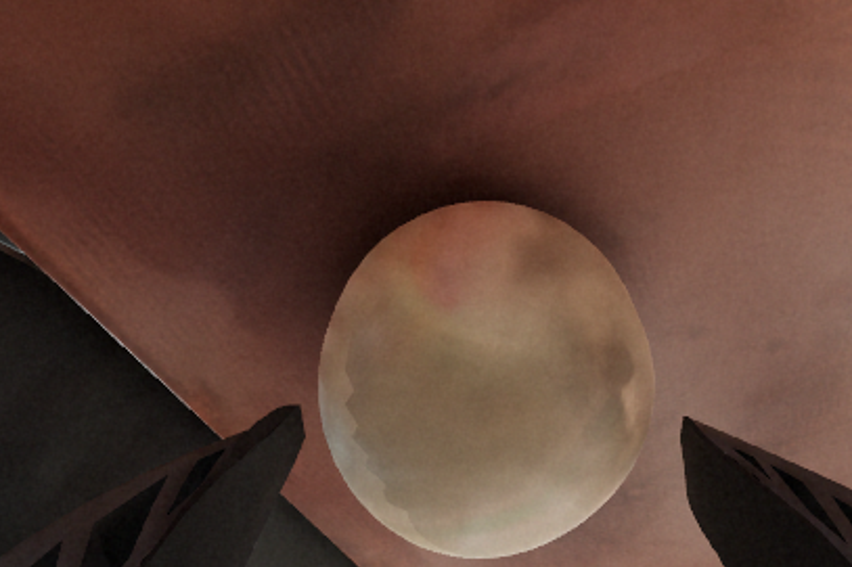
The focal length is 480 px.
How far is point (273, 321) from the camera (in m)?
0.136
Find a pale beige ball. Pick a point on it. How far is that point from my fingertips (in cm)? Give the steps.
Where the fingertips would meet: at (487, 462), depth ≈ 10.0 cm
Pale beige ball: at (516, 396), depth ≈ 7.9 cm
Ahead = object depth − fingertip depth = 7.9 − 10.0 = -2.1 cm
Right of the fingertips ≈ 0.4 cm
Down from the fingertips ≈ -1.9 cm
Total distance = √(ahead² + right² + down²) = √((-2.1)² + 0.4² + (-1.9)²) = 2.9 cm
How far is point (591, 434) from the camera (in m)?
0.082
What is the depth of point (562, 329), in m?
0.083
